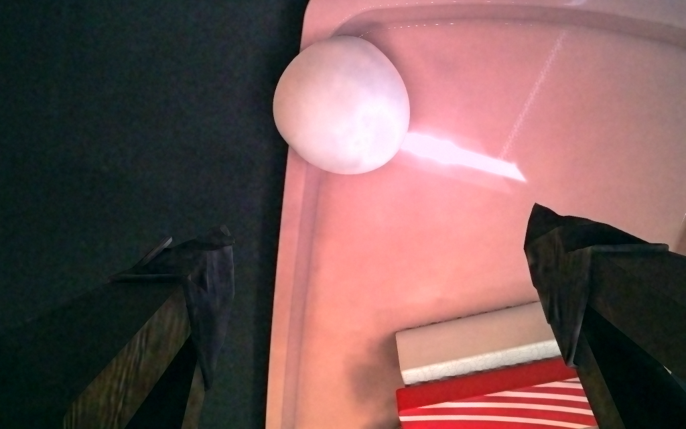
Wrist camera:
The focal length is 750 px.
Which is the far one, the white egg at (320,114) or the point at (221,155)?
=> the point at (221,155)
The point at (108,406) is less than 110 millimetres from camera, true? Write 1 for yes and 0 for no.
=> 1
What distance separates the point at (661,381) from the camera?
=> 116 millimetres
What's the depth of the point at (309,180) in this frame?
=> 234 millimetres
